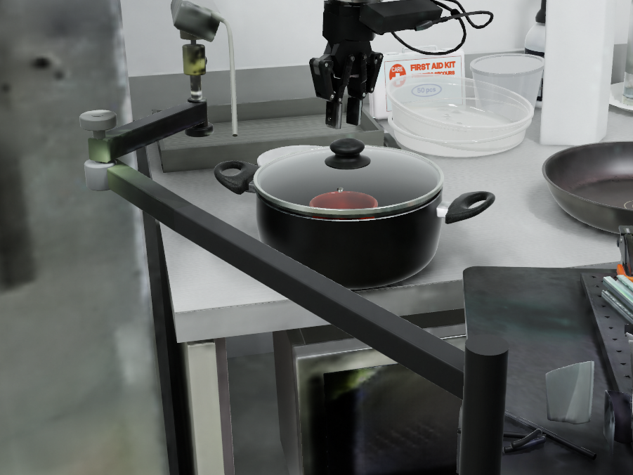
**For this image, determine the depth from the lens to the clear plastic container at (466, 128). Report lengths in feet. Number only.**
5.7

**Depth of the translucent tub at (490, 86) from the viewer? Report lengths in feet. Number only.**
6.3

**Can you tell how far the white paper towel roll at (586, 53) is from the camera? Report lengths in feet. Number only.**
5.8

